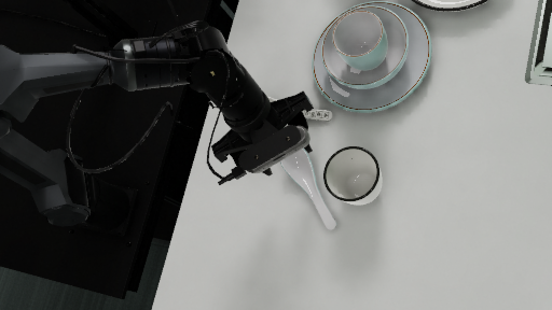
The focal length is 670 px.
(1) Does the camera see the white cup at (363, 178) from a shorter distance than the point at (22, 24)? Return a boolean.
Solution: true
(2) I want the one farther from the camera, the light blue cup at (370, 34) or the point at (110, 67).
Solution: the light blue cup at (370, 34)
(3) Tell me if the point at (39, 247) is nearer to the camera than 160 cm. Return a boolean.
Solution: true
